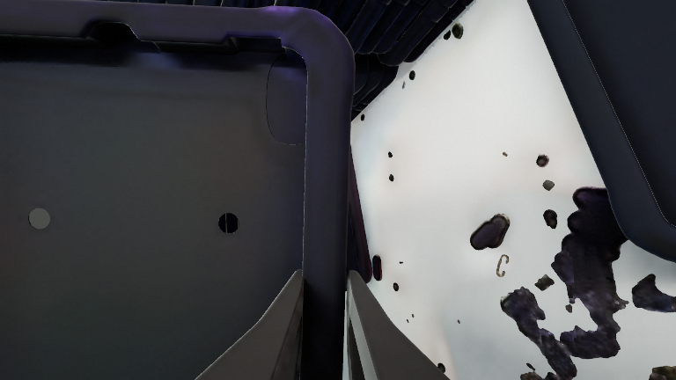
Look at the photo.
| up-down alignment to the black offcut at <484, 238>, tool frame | Down: 69 millimetres. |
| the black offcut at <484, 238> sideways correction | Right: 123 millimetres. |
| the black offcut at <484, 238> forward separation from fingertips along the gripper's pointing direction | 116 millimetres. |
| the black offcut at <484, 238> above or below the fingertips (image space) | Above. |
